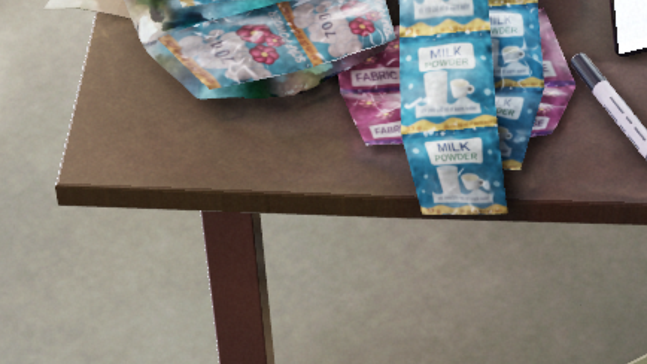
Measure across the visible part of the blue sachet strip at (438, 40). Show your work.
Real span ~ 8.2 cm
Edge pixels: (399, 44), (490, 36)
Span in the image = sqrt((490 - 399)**2 + (44 - 36)**2) = 91 px
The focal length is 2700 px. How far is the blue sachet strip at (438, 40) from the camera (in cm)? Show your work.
Distance = focal length * real span / span in the image = 2700 * 8.2 / 91 = 243.3 cm
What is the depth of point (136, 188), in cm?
237.3
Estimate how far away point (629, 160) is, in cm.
240.8
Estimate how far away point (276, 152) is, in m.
2.404
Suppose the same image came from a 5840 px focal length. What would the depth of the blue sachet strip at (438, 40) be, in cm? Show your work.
Distance = focal length * real span / span in the image = 5840 * 8.2 / 91 = 526.2 cm
